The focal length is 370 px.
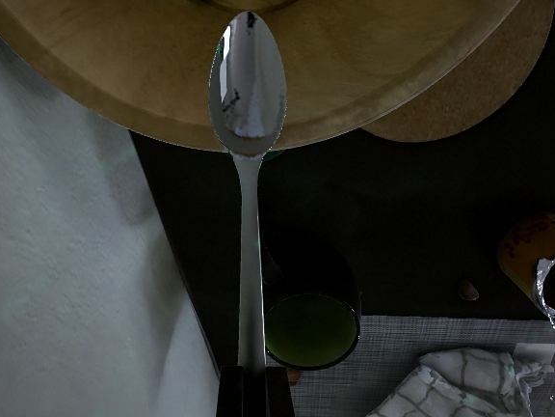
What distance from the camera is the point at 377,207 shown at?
0.396 m

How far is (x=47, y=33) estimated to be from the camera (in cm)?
19.7

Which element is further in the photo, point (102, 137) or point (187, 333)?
point (187, 333)

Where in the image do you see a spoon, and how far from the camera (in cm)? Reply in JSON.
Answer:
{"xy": [257, 67], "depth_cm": 15.2}

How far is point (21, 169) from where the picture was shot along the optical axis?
204mm

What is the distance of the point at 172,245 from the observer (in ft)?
1.359

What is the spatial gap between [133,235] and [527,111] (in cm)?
37.1

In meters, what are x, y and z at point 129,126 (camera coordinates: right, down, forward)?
(-0.084, -0.046, 0.206)

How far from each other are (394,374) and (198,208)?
0.328 m

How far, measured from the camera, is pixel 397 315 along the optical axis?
45.5 cm

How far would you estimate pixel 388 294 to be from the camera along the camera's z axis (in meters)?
0.443

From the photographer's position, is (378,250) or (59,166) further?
(378,250)

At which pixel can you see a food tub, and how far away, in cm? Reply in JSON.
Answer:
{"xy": [538, 243], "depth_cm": 37.0}

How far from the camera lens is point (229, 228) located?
40.6cm

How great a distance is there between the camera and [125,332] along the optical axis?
288 mm

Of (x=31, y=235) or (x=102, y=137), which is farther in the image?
(x=102, y=137)

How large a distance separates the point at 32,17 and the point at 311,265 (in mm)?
263

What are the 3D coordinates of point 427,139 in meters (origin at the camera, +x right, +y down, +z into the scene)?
(0.136, -0.063, 0.358)

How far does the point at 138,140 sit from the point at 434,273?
0.347 metres
